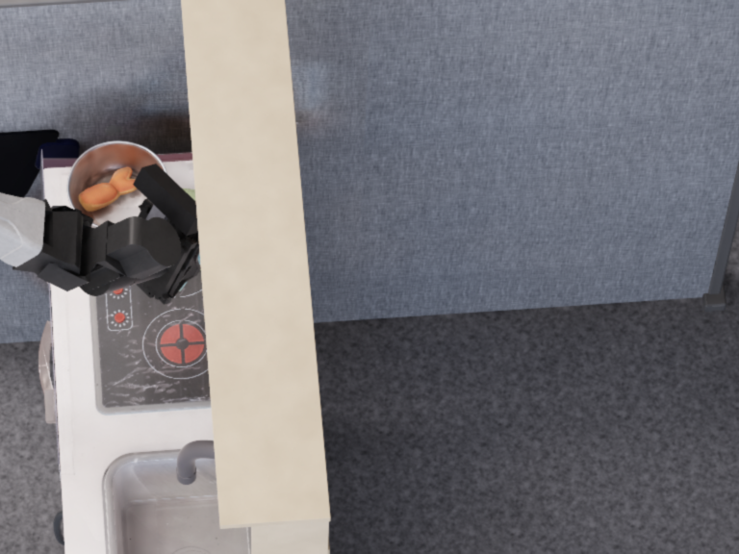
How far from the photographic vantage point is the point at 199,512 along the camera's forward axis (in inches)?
174.83

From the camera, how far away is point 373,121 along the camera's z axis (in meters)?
4.700

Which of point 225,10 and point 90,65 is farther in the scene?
point 90,65

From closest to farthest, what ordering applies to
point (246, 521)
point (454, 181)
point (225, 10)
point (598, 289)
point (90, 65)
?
1. point (246, 521)
2. point (225, 10)
3. point (90, 65)
4. point (454, 181)
5. point (598, 289)

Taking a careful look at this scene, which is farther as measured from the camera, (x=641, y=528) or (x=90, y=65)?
(x=641, y=528)

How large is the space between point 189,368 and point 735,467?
38.42 inches

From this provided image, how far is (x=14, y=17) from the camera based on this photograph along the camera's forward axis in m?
4.406

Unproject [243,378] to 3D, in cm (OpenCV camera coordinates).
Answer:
(-13.0, 10.5, 397.2)

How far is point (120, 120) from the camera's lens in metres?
4.644

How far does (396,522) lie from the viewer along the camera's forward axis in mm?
5067

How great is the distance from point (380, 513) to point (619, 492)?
0.319m

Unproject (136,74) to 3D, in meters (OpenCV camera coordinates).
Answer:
(-0.277, -0.240, 4.547)

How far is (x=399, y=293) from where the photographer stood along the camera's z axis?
16.838 ft

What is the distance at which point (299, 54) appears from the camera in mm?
4538

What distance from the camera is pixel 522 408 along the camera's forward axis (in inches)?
202.62

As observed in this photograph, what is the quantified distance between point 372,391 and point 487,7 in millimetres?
832

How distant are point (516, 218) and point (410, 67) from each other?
43.8 cm

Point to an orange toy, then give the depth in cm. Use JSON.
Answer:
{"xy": [92, 202], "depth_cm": 451.6}
